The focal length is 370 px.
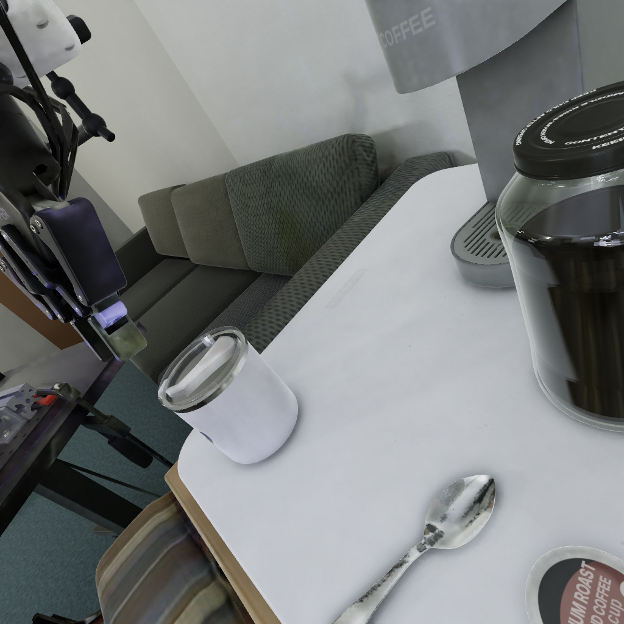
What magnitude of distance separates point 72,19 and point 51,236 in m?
0.56

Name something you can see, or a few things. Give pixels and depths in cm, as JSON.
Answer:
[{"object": "silver spoon", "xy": [453, 515], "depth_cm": 23.3}, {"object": "white mug", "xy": [253, 422], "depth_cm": 31.9}]

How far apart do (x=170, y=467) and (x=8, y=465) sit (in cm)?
22.2

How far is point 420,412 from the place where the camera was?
0.30 metres

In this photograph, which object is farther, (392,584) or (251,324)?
(251,324)

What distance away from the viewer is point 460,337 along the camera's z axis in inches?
13.23

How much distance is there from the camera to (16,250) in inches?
8.69

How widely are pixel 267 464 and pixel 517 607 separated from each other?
21.2cm

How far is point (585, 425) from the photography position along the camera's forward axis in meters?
0.23

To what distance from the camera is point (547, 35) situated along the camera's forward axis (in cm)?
27.3

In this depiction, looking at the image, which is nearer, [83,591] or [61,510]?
[83,591]

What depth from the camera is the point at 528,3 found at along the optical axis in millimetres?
226

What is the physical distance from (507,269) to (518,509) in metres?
0.20

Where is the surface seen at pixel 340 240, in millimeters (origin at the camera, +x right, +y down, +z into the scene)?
(57, -144, 733)

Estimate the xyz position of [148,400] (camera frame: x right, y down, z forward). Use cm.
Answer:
(-87.2, 47.4, 195.3)

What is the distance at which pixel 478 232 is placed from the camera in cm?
38.6

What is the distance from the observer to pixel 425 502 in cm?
24.8

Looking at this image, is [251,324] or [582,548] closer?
[582,548]
